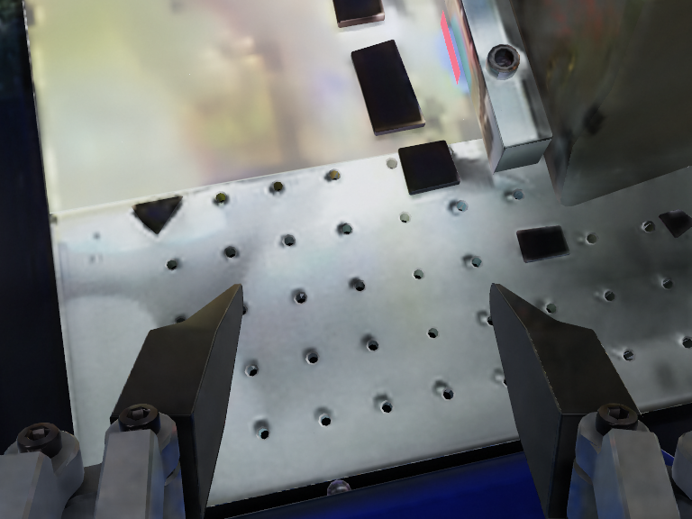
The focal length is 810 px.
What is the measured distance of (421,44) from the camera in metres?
0.365

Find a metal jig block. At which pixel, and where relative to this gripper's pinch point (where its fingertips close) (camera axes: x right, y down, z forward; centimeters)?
[494,84], offset (5.6, -7.8, 15.0)

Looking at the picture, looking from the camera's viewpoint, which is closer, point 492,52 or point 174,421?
point 174,421

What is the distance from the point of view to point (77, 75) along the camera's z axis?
361 mm

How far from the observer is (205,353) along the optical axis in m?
0.136

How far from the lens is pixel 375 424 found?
0.318 m

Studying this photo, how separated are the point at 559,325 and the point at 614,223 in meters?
0.210

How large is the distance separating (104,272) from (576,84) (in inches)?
7.84

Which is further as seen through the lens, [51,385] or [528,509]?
[51,385]

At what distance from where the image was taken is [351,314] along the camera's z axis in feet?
1.084

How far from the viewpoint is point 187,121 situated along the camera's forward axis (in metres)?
0.355

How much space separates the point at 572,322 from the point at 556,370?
206mm

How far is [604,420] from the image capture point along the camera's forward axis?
11.3 centimetres

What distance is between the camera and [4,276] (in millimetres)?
345

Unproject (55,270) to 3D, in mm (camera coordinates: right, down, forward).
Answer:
(-120, 5, 336)

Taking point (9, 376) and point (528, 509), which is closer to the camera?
point (528, 509)

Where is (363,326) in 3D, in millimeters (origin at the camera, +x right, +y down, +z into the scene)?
(7, 27, 329)

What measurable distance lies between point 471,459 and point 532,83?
0.153 metres
